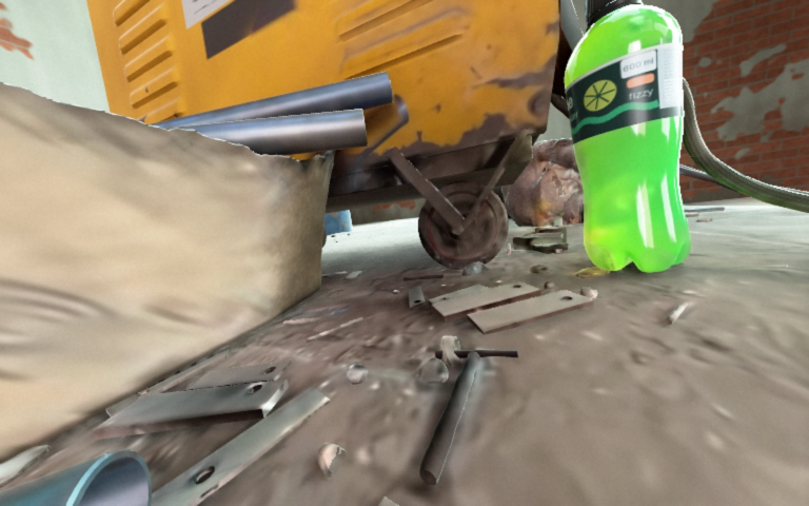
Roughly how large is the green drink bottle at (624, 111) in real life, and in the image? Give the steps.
True size ≈ 17.3 cm
Endpoints: (620, 7), (632, 261)
Size in pixels = √((632 − 620)² + (261 − 7)²) = 254 px
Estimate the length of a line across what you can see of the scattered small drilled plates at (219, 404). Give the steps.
True size ≈ 7.9 cm
Endpoints: (108, 419), (281, 396)
Size in pixels = √((281 − 108)² + (419 − 396)²) = 175 px
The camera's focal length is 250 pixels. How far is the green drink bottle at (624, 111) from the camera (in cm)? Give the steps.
Distance from the camera = focal length × true size / size in pixels = 250 × 17.3 / 254 = 17.0 cm
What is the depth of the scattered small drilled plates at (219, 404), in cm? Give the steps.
Distance from the camera = focal length × true size / size in pixels = 250 × 7.9 / 175 = 11.3 cm
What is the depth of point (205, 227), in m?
0.154
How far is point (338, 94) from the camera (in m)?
0.214
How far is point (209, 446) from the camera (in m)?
0.095
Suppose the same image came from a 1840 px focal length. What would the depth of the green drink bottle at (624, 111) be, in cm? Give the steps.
Distance from the camera = focal length × true size / size in pixels = 1840 × 17.3 / 254 = 125.3 cm
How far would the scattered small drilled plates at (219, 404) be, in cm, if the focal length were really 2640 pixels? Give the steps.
Distance from the camera = focal length × true size / size in pixels = 2640 × 7.9 / 175 = 119.2 cm
